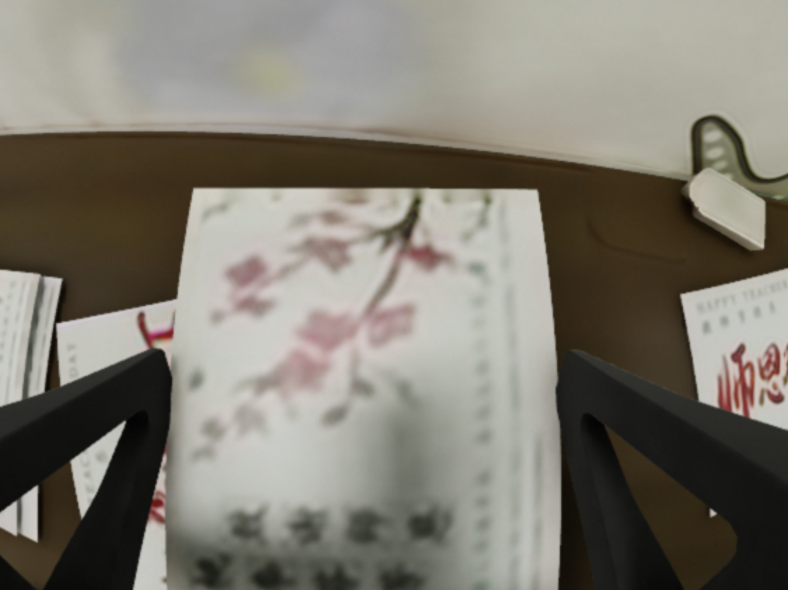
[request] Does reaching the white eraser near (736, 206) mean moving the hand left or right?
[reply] right
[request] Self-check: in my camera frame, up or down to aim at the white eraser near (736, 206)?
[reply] up
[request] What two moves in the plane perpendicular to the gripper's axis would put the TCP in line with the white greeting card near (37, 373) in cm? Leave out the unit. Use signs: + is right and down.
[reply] (-13.1, 3.9)
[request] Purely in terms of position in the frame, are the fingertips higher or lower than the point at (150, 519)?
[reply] higher
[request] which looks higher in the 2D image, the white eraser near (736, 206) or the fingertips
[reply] the white eraser near (736, 206)
